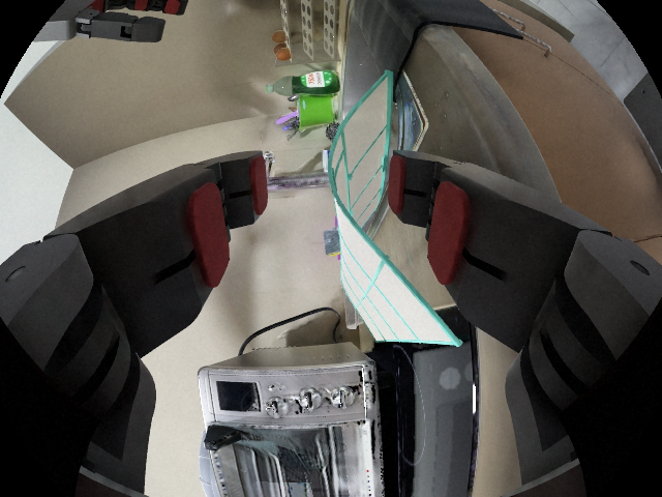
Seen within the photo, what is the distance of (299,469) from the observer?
9.85 inches

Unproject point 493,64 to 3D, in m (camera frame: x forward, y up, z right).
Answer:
(0.187, 0.208, 0.185)

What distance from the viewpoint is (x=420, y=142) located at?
0.664 feet

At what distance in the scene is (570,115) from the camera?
176mm

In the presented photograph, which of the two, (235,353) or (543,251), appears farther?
(235,353)

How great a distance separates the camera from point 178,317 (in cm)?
6.5

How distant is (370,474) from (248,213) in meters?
0.375

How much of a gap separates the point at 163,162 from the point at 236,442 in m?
1.051

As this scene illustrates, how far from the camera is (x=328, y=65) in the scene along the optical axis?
2.380ft

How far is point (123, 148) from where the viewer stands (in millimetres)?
890

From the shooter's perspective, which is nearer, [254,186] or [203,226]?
[203,226]

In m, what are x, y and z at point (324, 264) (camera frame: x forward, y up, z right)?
(0.746, -0.048, -0.020)

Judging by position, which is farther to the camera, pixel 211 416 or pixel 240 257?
pixel 240 257

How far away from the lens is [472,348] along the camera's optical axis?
0.442ft

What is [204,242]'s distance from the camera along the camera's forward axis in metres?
0.072

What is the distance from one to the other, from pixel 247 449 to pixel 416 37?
516mm

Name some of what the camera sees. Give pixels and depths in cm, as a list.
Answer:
- teal gridded panel (368, 162): 30.3 cm
- green dish soap bottle (330, 84): 68.3 cm
- clear egg tray (324, 51): 64.3 cm

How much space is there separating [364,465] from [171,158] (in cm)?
116.4
